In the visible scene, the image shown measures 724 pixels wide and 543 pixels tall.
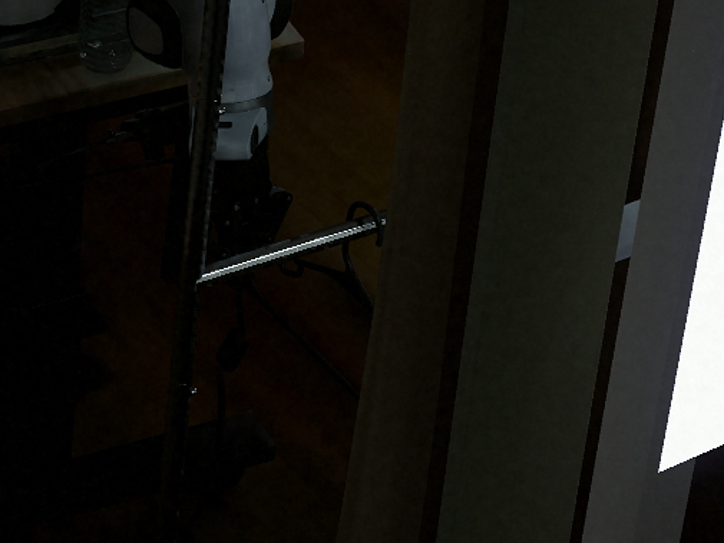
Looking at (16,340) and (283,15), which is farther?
(16,340)

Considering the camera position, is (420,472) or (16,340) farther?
(16,340)

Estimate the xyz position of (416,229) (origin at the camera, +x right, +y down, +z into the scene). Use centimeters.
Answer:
(3.7, -2.8, 270.8)

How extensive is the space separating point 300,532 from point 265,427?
19.8 centimetres

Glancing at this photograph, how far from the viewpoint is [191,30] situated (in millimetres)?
4079

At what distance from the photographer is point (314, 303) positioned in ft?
17.340

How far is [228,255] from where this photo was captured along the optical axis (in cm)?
419.8

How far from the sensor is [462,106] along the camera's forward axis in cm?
261.1

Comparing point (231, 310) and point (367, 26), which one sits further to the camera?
point (367, 26)

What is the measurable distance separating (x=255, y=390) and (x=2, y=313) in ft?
2.042

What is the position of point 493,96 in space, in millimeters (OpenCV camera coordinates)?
(90, -120, 2743)

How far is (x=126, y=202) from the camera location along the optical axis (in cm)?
541.7

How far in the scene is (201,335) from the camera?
521.0 centimetres

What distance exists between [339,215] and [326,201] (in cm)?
3.5

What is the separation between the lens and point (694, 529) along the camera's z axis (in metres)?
3.147

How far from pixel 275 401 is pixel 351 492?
2225mm

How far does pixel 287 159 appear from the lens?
5526mm
